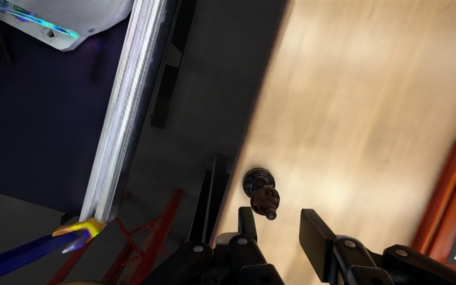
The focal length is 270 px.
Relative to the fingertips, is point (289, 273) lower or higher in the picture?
lower

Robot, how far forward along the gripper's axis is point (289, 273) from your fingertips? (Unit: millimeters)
~81 mm

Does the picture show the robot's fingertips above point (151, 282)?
yes

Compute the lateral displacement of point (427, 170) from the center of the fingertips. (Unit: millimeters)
150 mm right

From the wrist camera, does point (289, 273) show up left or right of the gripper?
right

